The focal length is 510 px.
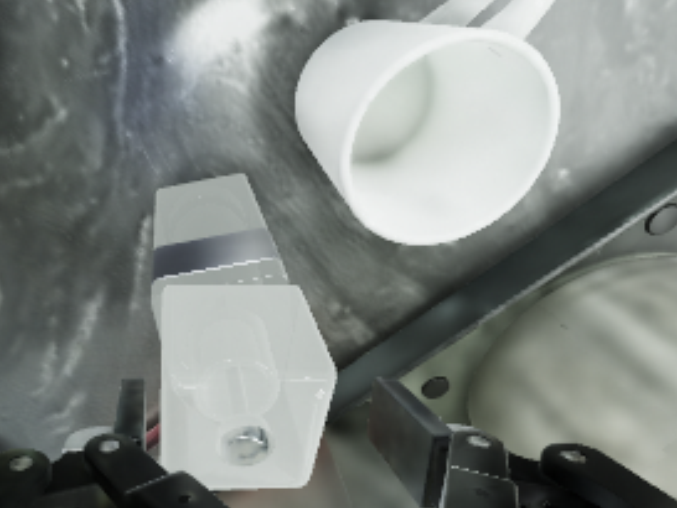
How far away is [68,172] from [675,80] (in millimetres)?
293

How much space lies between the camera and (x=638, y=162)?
32.9 centimetres

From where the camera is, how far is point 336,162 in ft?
0.61

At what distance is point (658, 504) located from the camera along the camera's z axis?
0.12m

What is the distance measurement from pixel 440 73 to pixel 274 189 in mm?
87

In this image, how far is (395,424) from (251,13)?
0.18 meters

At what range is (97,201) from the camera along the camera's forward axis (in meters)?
0.24

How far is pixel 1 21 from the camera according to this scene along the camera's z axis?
0.626 ft

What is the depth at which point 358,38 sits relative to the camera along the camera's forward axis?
0.706 feet

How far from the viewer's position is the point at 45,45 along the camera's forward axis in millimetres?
201

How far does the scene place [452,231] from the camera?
0.690ft

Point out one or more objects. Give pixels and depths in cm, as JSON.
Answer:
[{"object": "white mug", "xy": [442, 85], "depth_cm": 25.4}, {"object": "translucent rectangular container", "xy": [234, 236], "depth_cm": 19.3}]

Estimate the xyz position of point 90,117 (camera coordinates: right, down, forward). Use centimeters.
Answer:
(-11.7, -6.4, 21.9)

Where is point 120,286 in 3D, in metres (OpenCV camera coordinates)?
(-0.125, 0.018, 0.261)

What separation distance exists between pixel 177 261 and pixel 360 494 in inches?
6.65
